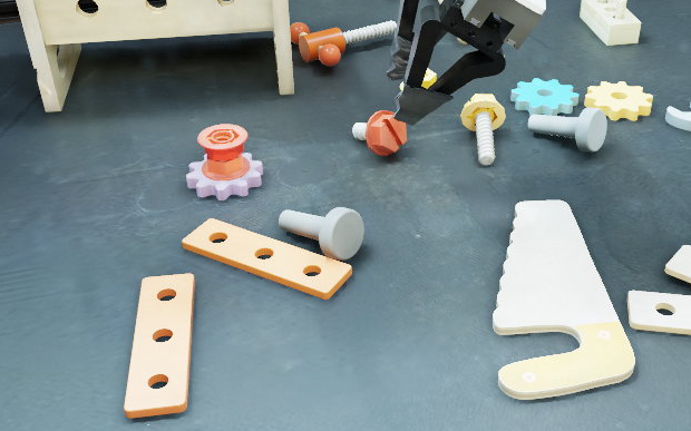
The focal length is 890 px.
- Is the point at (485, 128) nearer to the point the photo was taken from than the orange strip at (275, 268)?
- no
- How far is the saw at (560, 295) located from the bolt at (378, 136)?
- approx. 7.7 inches
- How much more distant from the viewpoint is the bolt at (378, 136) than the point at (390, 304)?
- approx. 4.8 inches
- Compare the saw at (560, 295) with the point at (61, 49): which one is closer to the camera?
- the saw at (560, 295)
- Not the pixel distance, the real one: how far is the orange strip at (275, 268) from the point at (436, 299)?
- approx. 3.9 inches
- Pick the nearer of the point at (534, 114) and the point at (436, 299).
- the point at (436, 299)
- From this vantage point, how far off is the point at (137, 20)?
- approx. 27.7 inches
